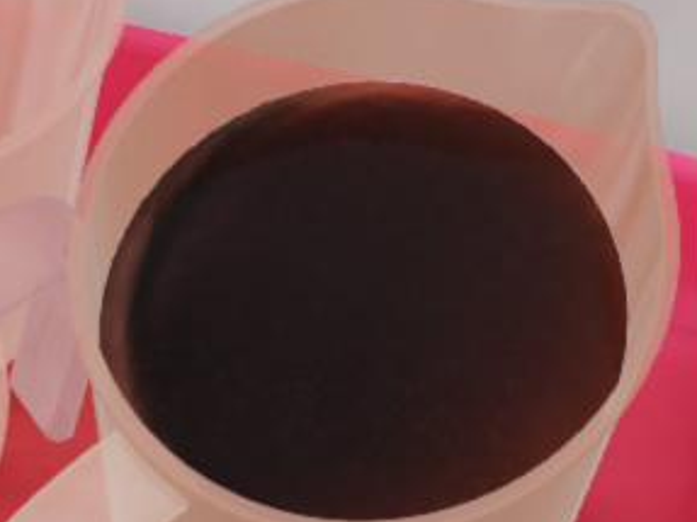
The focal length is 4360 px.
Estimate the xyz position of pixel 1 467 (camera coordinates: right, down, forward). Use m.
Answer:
(-0.077, 0.046, 0.967)

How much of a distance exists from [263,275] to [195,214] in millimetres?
19

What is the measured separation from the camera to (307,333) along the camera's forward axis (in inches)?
32.73

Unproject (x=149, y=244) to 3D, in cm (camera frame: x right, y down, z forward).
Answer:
(-3.8, -0.3, 84.1)

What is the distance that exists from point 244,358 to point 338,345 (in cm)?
1.8

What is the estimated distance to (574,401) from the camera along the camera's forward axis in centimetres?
82.4

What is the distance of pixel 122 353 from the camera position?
830 millimetres

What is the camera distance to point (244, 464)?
819 millimetres

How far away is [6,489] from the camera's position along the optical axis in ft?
3.166

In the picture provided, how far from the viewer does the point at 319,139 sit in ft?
2.791

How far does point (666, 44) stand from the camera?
1.034 m

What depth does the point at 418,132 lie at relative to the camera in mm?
851

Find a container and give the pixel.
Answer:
(319, 297)
